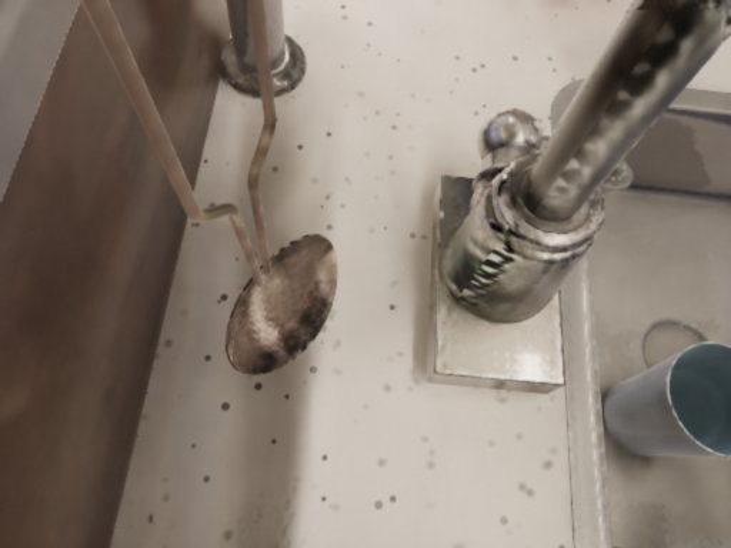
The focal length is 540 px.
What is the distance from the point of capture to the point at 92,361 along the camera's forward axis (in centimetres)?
16.4

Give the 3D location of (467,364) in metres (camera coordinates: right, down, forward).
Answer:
(0.039, 0.034, 0.204)

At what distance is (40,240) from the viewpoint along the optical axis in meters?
0.13

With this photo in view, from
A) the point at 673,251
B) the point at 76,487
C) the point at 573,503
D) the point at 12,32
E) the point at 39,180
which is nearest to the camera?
the point at 12,32

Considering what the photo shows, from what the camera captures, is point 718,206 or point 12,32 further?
point 718,206

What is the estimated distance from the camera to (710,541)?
0.866ft

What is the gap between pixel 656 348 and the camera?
30.3 cm

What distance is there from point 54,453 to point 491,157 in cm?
17.1

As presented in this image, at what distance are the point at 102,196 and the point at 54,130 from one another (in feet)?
0.10

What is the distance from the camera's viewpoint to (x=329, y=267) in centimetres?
15.1

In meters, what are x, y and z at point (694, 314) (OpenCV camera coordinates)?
(0.189, 0.023, 0.310)

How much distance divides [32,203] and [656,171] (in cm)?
32.3

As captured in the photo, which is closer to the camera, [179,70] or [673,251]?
[179,70]

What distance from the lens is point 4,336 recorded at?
121mm

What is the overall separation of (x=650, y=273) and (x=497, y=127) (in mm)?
172

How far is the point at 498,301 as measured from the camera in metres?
0.19

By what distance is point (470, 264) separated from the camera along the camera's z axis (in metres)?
0.19
